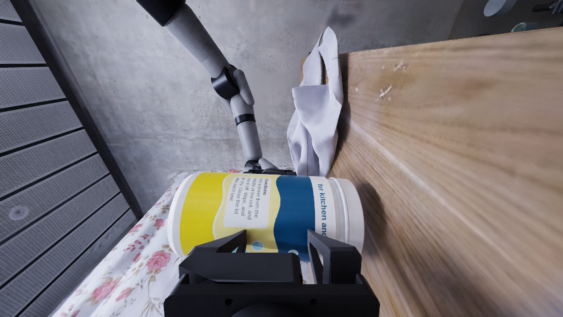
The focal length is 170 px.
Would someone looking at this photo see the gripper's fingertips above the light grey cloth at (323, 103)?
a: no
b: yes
a
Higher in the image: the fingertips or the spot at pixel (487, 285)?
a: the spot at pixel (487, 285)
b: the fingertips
b
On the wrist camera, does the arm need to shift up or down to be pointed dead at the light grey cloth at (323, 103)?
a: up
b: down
a
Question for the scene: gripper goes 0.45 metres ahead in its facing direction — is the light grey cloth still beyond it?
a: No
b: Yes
a
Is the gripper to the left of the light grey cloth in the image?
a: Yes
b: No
a
